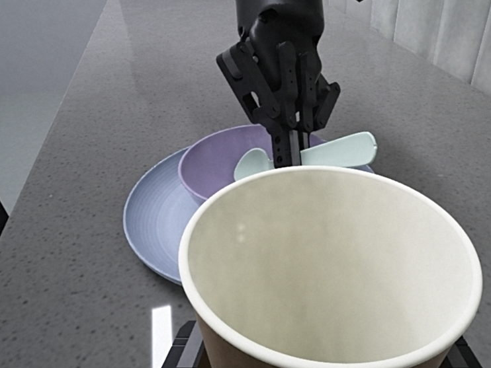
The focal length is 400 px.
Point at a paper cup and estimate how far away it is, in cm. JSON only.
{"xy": [281, 275], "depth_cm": 17.7}
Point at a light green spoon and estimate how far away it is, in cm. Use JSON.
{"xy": [358, 148], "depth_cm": 28.1}
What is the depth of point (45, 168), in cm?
45.0
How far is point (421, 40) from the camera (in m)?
0.793
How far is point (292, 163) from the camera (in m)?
0.312
